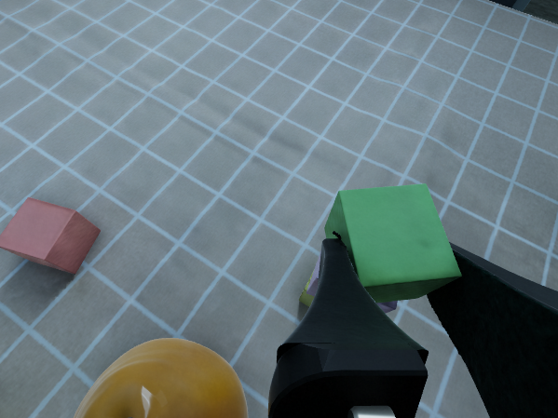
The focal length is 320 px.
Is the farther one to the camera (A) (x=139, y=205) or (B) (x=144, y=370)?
(A) (x=139, y=205)

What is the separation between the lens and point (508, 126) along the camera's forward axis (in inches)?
11.23

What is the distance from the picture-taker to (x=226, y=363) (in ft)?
0.537

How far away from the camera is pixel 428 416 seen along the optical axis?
0.610 ft

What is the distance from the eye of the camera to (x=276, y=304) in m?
0.209

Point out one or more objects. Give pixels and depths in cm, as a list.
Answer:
- pink cube (56,233): 19.3 cm
- green cube (378,221): 10.6 cm

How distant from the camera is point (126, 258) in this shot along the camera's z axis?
0.731 feet

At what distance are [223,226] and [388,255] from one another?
0.155m

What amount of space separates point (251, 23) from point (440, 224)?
32.5 cm

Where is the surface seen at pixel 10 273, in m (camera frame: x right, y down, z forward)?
(-0.182, 0.044, 0.216)

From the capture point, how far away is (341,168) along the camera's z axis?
0.260m

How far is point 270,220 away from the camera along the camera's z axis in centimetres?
23.8

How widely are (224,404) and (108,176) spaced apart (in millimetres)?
193

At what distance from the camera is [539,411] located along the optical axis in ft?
0.229

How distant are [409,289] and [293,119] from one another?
0.208m

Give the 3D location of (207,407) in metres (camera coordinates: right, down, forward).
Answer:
(-0.029, 0.081, 0.130)

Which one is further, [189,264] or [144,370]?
[189,264]

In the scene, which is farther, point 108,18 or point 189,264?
point 108,18
